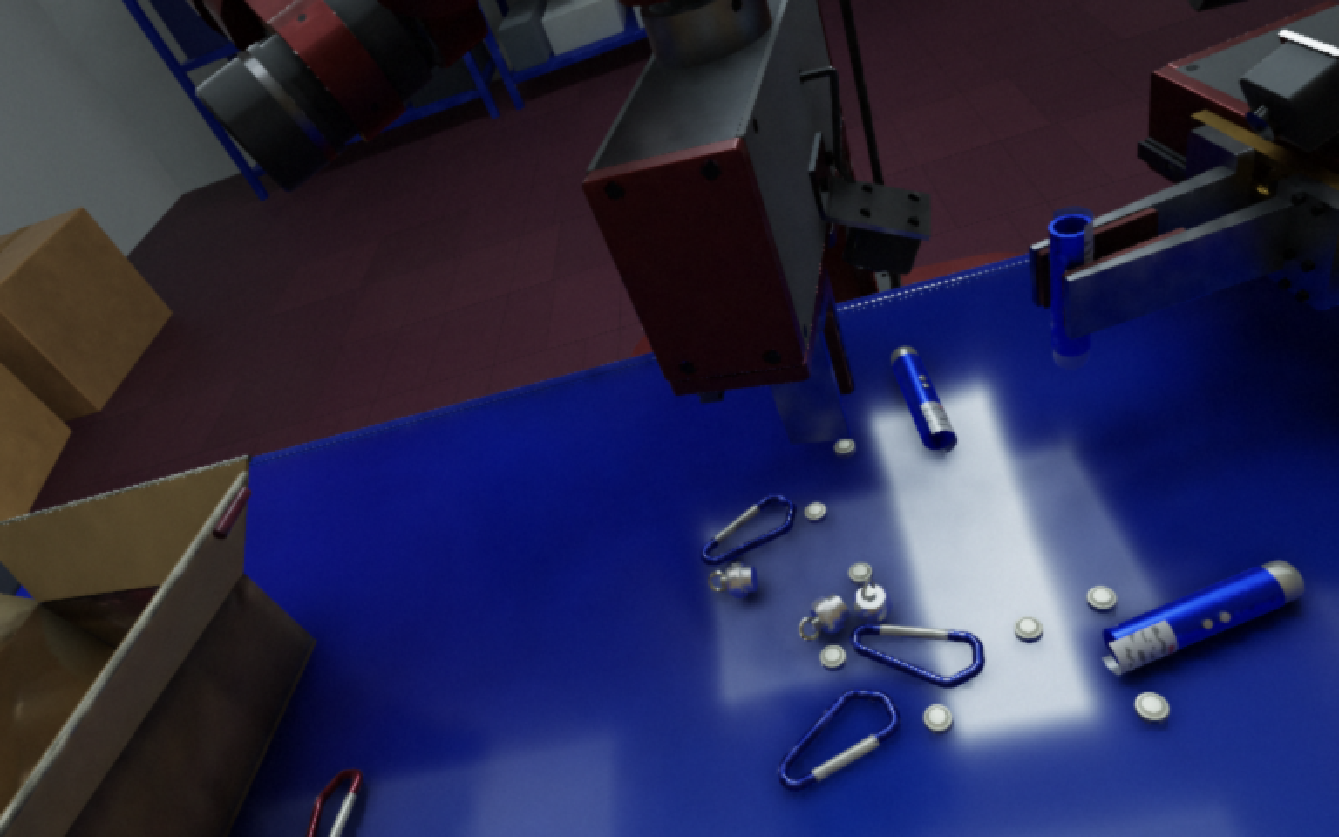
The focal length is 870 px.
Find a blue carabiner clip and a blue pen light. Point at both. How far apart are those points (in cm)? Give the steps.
Blue carabiner clip: pixel (783, 776), depth ≈ 27.4 cm
Blue pen light: pixel (1137, 635), depth ≈ 26.1 cm
Difference in the image plane ≈ 11.5 cm
Depth difference = 27.4 - 26.1 = 1.3 cm
Distance = √(difference in the image plane² + depth difference²) = √(11.5² + 1.3²) = 11.6 cm
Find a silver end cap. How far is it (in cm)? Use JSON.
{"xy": [731, 581], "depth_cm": 32.8}
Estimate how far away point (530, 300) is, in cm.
209.7
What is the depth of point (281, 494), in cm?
49.4
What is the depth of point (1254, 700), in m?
0.250
